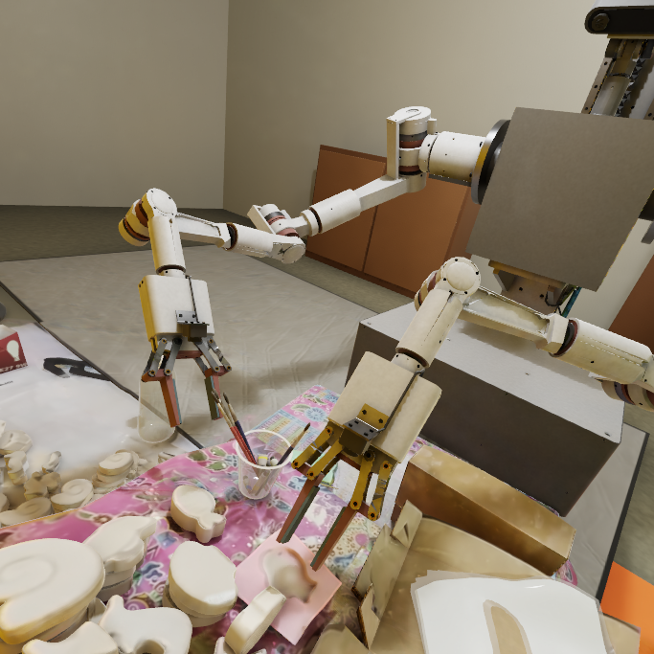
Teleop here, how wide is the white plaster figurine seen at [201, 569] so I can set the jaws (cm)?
The white plaster figurine seen at [201, 569]: about 6.0 cm.
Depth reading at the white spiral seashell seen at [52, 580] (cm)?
Approximately 27.7 cm.
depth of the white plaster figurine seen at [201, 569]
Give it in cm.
Maybe 33.5 cm.
